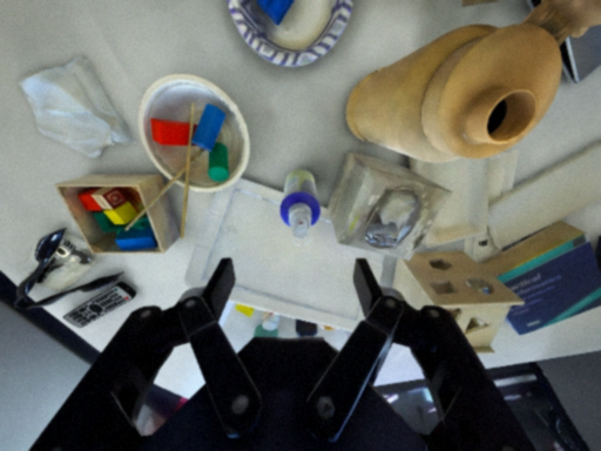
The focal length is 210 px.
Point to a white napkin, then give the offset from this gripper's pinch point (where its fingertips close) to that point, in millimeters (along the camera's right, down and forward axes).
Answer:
[69, 103], offset (-346, -208, 159)

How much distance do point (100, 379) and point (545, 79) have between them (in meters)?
0.25

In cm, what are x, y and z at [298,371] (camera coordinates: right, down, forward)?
(-0.1, 5.4, 7.8)

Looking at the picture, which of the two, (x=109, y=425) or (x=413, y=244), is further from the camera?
(x=413, y=244)

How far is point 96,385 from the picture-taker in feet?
0.23

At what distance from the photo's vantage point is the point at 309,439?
0.06 meters

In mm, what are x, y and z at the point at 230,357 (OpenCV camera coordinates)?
(-25, 47, 75)

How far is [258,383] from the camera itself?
74mm

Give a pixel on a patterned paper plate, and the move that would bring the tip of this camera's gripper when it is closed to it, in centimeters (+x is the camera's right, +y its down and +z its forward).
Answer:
(308,29), offset (1.5, -28.9, 12.5)

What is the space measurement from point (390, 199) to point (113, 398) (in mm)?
269

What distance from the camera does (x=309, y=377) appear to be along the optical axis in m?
0.08

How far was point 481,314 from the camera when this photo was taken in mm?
357

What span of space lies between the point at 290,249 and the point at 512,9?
454mm

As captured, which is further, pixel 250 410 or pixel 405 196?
pixel 405 196

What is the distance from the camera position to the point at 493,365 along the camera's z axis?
2.130 feet

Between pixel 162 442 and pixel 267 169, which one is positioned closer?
pixel 162 442

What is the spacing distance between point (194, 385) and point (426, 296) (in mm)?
786

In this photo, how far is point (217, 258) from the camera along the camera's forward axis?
35.1 centimetres

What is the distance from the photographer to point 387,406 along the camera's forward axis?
6.9 cm
